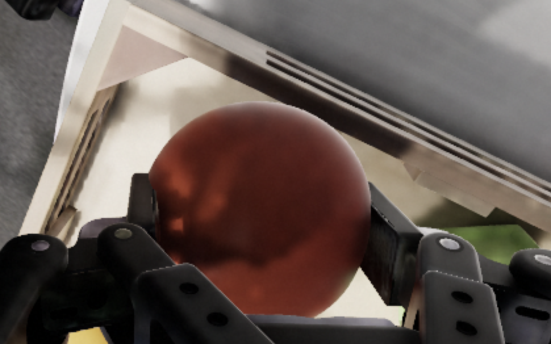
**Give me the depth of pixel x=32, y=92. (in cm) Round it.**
Its depth is about 98 centimetres.

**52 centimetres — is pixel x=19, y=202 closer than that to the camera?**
No.

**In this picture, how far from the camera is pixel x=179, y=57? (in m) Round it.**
0.18 metres or so.

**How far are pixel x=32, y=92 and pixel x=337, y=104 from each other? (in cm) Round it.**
I get 97 centimetres.

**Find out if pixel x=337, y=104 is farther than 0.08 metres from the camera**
Yes.

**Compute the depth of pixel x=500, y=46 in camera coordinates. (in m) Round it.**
It's 0.24 metres away.

